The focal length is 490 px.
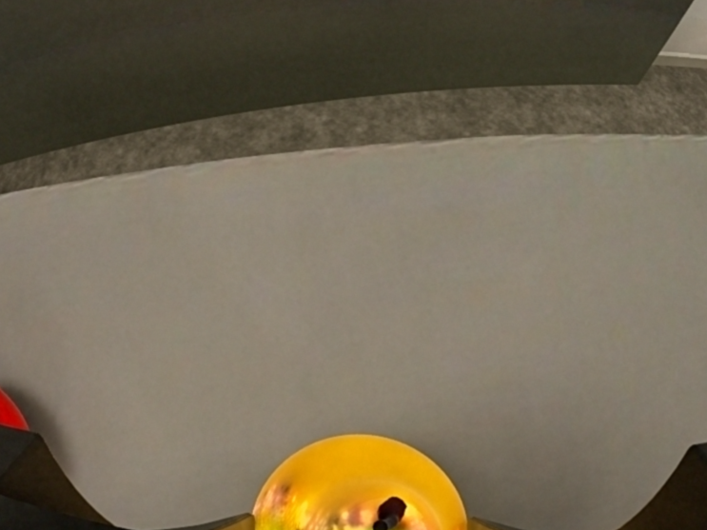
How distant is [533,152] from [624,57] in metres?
1.205

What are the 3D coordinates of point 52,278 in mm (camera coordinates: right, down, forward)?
(-178, 9, 252)

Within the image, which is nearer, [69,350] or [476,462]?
[476,462]

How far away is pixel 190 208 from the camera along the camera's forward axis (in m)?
0.266

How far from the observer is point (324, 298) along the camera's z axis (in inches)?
9.72

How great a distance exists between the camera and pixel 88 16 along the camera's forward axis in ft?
2.706

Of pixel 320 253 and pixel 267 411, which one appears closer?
pixel 267 411

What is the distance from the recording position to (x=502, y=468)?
0.215 meters

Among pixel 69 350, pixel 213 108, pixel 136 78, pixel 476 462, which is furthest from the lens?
pixel 213 108

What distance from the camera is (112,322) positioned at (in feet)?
0.798

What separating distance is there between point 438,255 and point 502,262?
3.5 centimetres

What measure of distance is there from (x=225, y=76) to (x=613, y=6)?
965 millimetres

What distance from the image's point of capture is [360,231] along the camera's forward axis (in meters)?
0.260

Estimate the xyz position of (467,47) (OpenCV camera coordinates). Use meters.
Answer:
(0.274, -0.534, 1.093)

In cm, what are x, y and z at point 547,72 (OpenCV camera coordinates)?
(53.1, -53.1, 120.4)

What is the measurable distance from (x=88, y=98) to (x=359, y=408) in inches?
45.72

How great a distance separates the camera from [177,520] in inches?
8.19

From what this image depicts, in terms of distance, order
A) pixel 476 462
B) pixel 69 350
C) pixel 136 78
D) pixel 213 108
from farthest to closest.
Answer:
pixel 213 108, pixel 136 78, pixel 69 350, pixel 476 462

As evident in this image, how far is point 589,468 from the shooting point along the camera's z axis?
21.3 cm

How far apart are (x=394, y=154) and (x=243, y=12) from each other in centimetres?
82.7

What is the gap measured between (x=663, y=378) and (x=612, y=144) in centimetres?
15.2

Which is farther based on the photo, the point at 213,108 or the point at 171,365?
the point at 213,108

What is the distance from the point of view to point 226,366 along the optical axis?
23.5 centimetres
